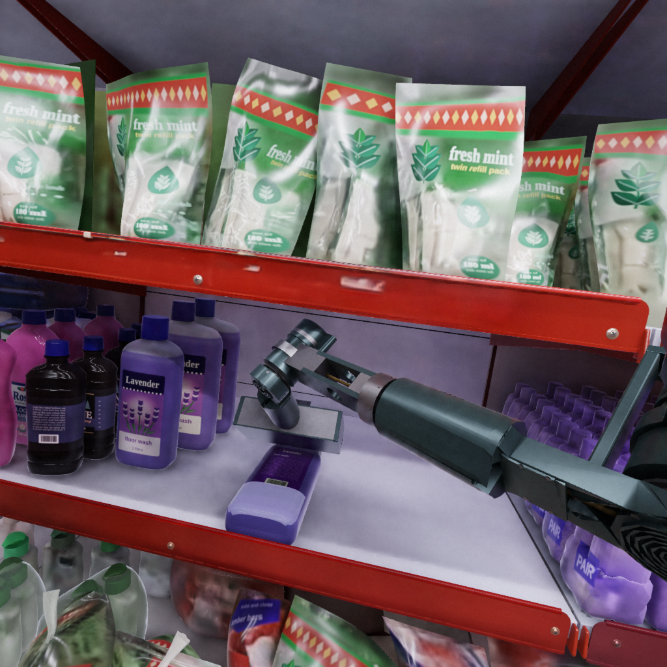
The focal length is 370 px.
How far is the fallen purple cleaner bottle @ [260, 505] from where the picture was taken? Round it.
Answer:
45 centimetres.
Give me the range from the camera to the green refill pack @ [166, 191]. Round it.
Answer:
43 centimetres.
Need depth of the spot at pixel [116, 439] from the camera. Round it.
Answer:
58 centimetres.
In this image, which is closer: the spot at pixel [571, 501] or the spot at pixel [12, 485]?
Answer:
The spot at pixel [571, 501].
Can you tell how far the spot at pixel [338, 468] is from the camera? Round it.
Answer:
66 centimetres.
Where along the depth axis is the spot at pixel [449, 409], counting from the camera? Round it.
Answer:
26 centimetres.
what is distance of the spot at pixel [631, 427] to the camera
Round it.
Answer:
24 centimetres.
